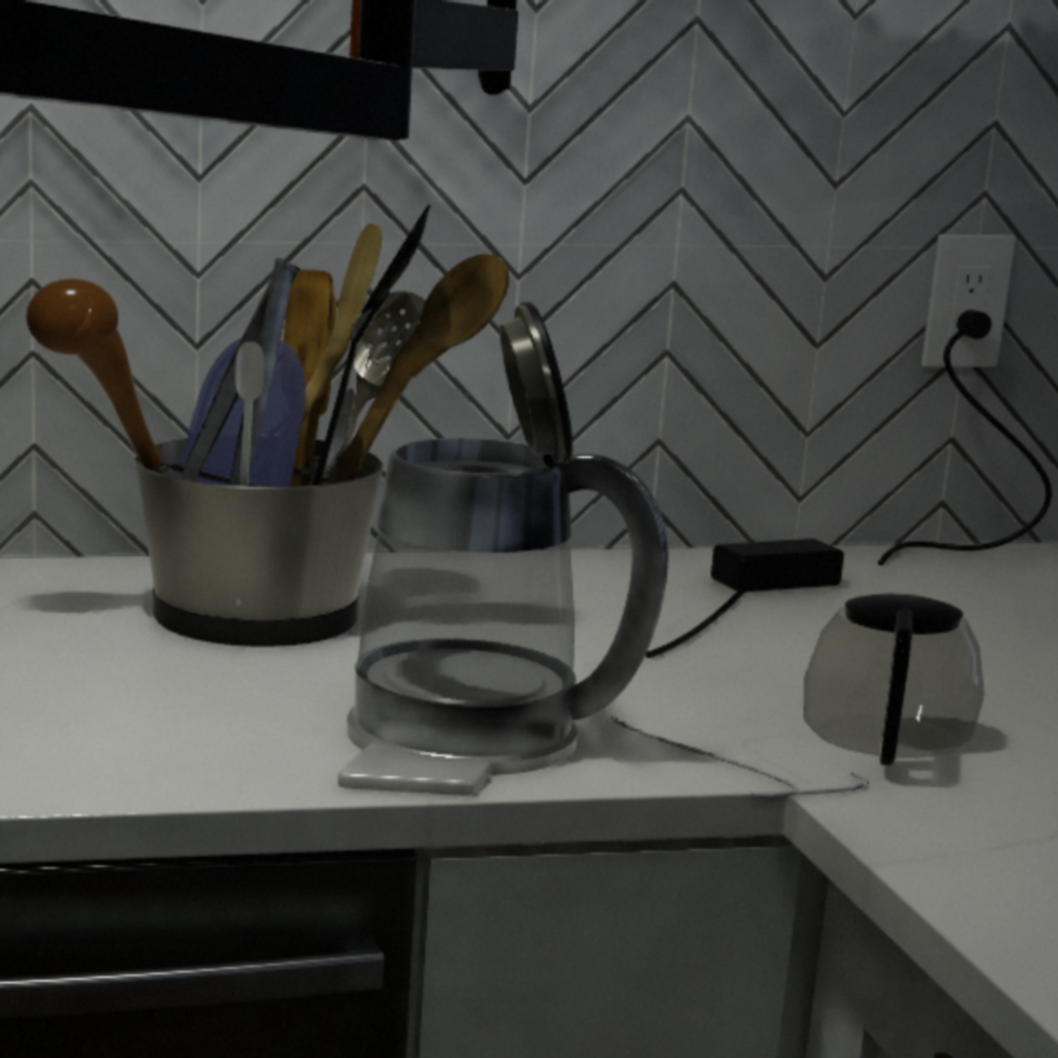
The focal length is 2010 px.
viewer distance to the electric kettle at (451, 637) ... 1.34 meters
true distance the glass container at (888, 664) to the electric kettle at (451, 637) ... 0.31 meters
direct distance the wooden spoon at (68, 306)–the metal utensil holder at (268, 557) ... 0.25 meters
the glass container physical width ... 0.12 meters
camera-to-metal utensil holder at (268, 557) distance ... 1.59 meters
